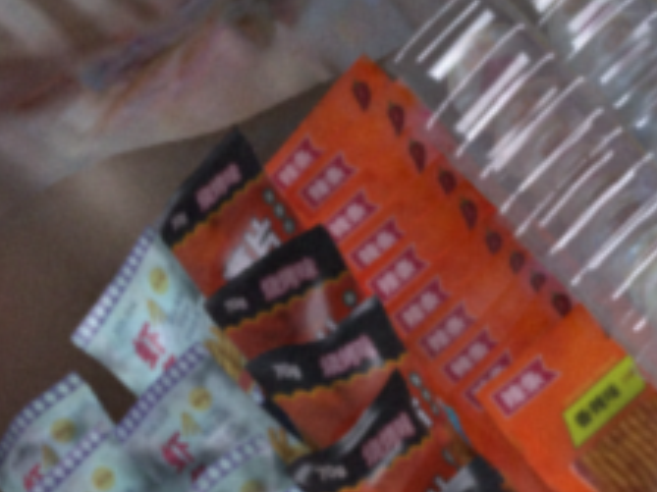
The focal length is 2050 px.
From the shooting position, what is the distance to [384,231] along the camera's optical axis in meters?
1.518

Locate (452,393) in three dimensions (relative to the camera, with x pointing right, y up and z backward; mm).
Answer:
(89, -105, -1465)

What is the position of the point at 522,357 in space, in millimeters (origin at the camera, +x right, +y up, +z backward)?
(138, -80, -1455)

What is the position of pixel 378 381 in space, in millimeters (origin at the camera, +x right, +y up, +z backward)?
(34, -93, -1401)

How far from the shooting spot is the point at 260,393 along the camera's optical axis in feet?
5.057

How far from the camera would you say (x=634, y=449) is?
1416 millimetres

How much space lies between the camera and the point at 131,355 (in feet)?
4.926

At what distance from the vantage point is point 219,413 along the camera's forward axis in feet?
4.855

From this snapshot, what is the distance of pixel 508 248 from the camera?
1.487 metres

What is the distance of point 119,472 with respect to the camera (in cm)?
149.1

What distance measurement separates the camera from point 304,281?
145.4 centimetres

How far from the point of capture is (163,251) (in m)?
1.519
